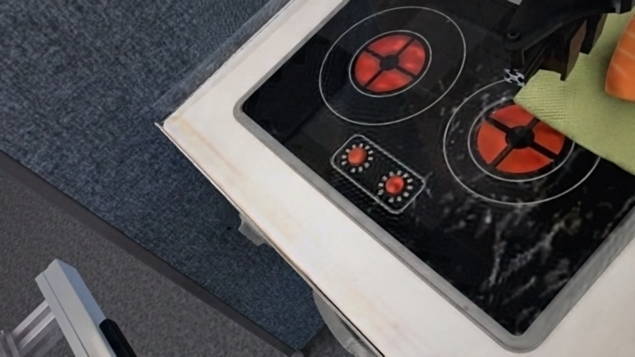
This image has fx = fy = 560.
Prompt: If you measured from the camera, would the spot at (524, 244) or the spot at (193, 33) be closer? Answer in a sentence.
Response: Of the spot at (524, 244) and the spot at (193, 33), the camera is closer to the spot at (524, 244).

Prompt: Give me the range from the camera to the spot at (418, 33). In centimeters, please. Answer in a sentence.
Response: The camera is separated from the spot at (418, 33) by 41.0 centimetres.

Prompt: Estimate how far the spot at (46, 23) lies from the spot at (193, 33) in the physical scene. In centimeters, please. Answer in a sentence.
Response: Measured point to point, the spot at (193, 33) and the spot at (46, 23) are 14.8 centimetres apart.

